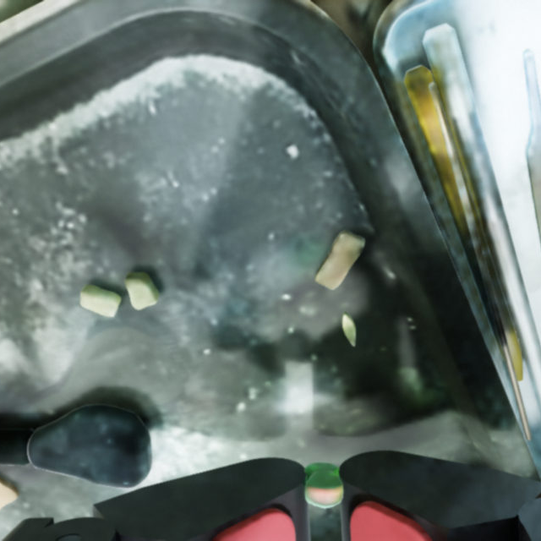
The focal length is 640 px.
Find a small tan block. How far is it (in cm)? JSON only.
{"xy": [350, 248], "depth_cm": 20.7}
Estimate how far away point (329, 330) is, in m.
0.223
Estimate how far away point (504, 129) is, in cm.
19.9
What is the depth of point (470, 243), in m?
0.206
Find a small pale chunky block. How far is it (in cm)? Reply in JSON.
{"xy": [143, 289], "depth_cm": 20.8}
